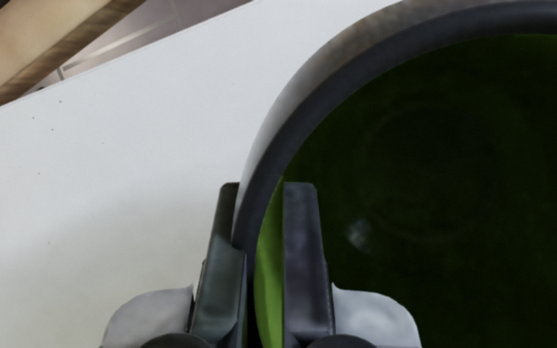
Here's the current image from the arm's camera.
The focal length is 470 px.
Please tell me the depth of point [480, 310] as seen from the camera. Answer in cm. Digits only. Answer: 15.4
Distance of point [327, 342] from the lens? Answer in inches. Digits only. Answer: 2.2
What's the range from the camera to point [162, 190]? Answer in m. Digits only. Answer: 0.263
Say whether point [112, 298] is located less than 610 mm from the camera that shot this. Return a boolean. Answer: True
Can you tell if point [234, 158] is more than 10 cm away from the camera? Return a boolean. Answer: True
